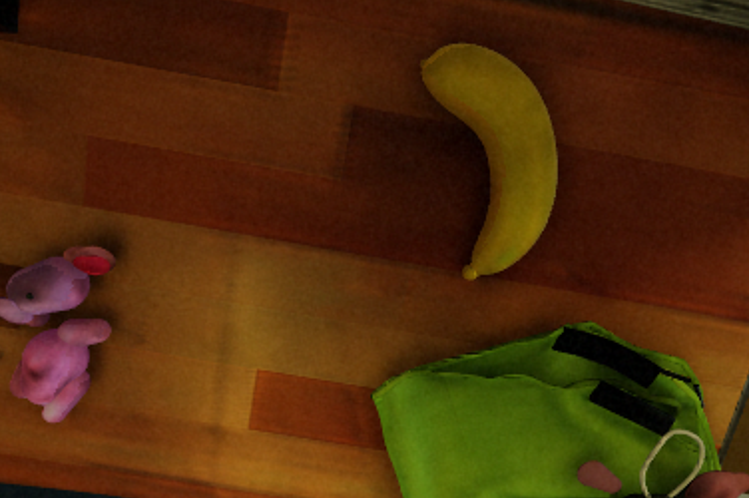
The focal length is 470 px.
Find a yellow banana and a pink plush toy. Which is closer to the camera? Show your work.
Yellow banana: pixel (520, 120), depth ≈ 16.7 cm
Pink plush toy: pixel (56, 375), depth ≈ 19.2 cm
Compare the depths: 16.7 < 19.2
Answer: yellow banana
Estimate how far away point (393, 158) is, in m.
0.195
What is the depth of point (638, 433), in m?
0.212
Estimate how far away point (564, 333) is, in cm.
19.4
